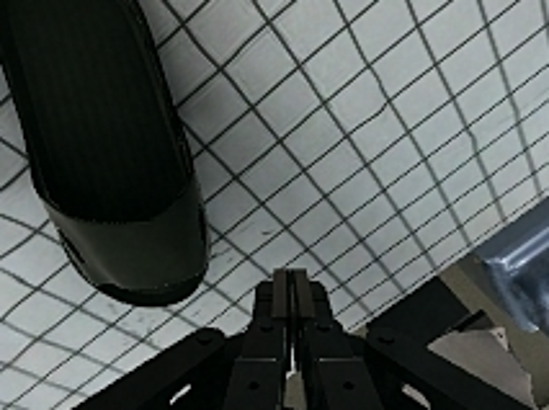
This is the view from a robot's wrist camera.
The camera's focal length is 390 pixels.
Q1. What is the depth value of the black slide sandal at (94, 73)? Answer in cm.
A1. 24.2

Q2. What is the depth value of point (6, 70)? Answer in cm.
A2. 22.2

Q3. What is the depth value of point (375, 117)? Answer in cm.
A3. 33.0

Q4. What is the depth value of point (439, 153)? Answer in cm.
A4. 37.2

Q5. What is the depth value of point (367, 81)? Answer in cm.
A5. 31.3

